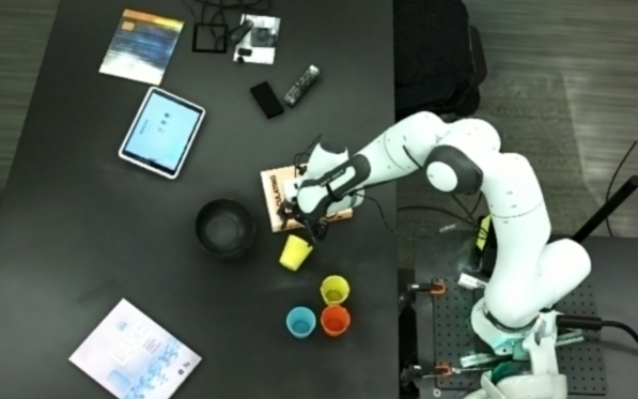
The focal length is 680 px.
(1) Which one is closer up, the leaflet seen at <140, 57> or the yellow cup seen at <295, 251>? Answer in a sentence.
Solution: It's the yellow cup.
(2) Which one is closer up, pixel <510, 82> or the tablet seen at <150, 144>? Answer in a sentence.
Solution: It's the tablet seen at <150, 144>.
(3) Which one is closer up, pixel <271, 374> or pixel <126, 83>? Answer in a sentence.
Solution: It's pixel <271, 374>.
(4) Q: distance between the leaflet seen at <140, 57> and the light purple book seen at <143, 354>? Tell me briefly.
Solution: Looks like 1.00 m.
(5) Determine whether the black bowl seen at <228, 232> is positioned at a distance of less than 1 m from the camera.
Solution: no
(6) Could you check which is nearer to the camera, pixel <549, 251> or pixel <289, 384>? Tell me briefly.
Solution: Pixel <549, 251>.
